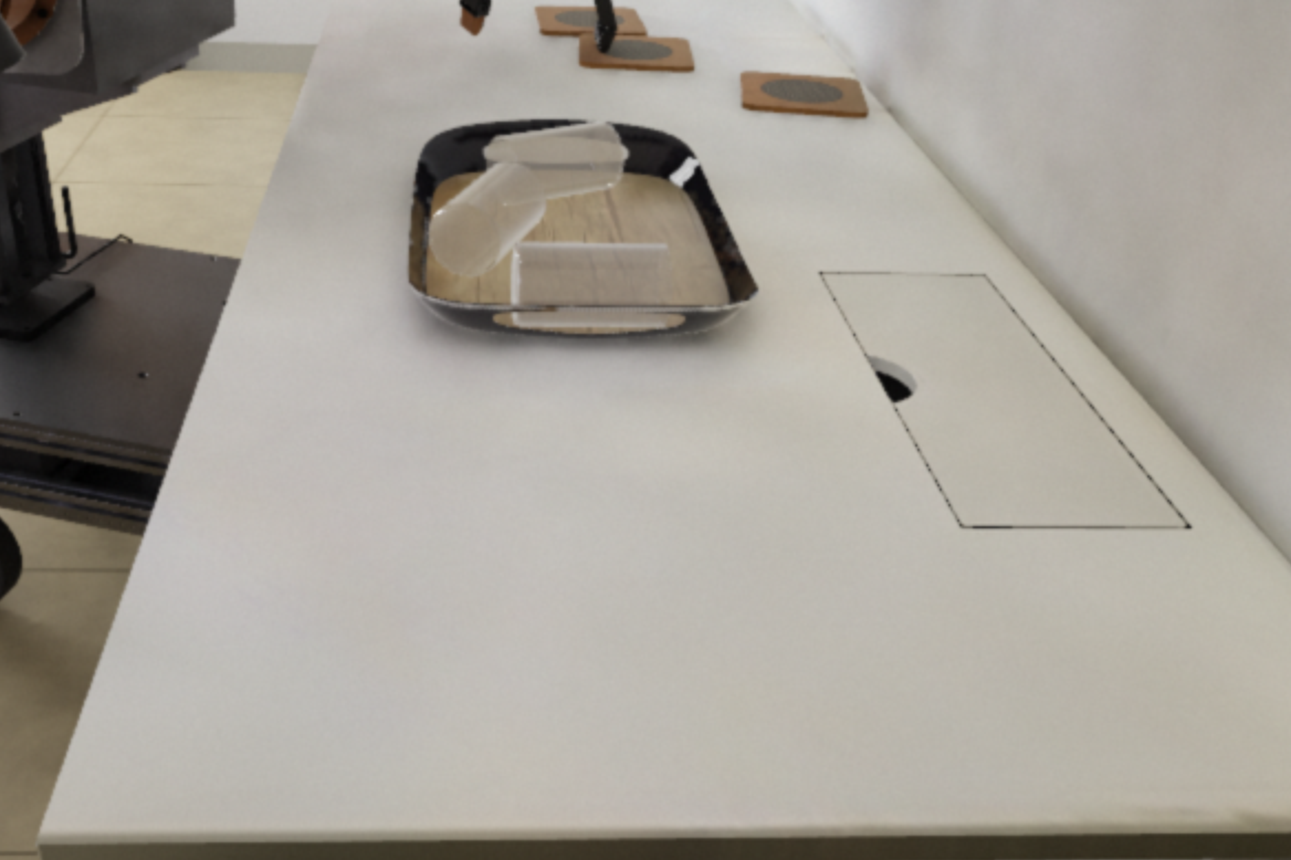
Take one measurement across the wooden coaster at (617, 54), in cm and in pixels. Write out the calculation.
Real size ≈ 14.8 cm
Edge pixels: (579, 50), (691, 55)
Apparent size = √((691 − 579)² + (55 − 50)²) = 112 px
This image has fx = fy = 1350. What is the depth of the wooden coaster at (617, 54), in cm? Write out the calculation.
Depth = focal length × real size / apparent size = 1350 × 14.8 / 112 = 178.4 cm
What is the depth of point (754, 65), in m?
1.78
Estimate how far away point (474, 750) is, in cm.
66.7
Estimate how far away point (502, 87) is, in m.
1.65
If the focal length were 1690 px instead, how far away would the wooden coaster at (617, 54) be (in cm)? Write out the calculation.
Depth = focal length × real size / apparent size = 1690 × 14.8 / 112 = 223.3 cm
